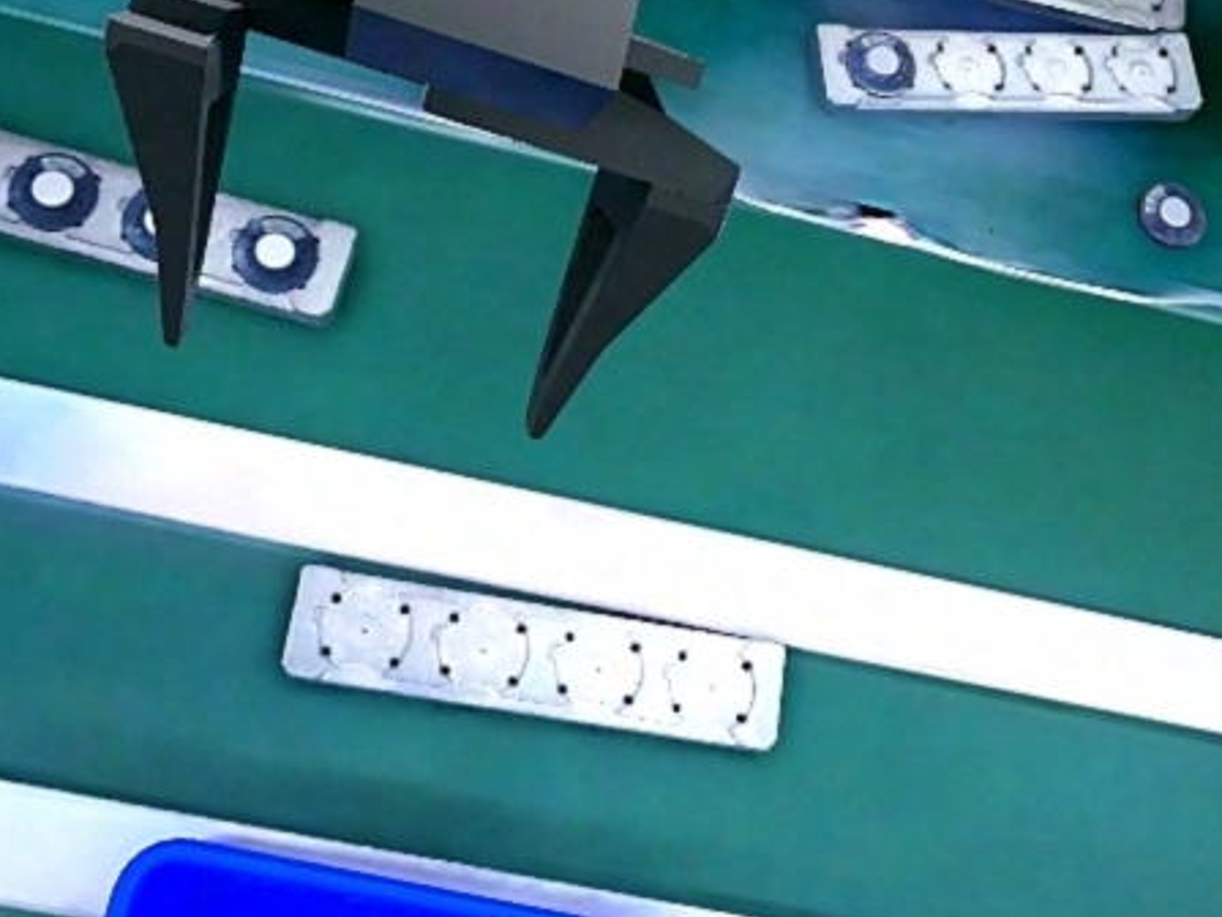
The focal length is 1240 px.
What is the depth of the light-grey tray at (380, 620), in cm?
53.0
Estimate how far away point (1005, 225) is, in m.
0.642
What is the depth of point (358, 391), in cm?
56.3
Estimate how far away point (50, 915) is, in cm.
48.4
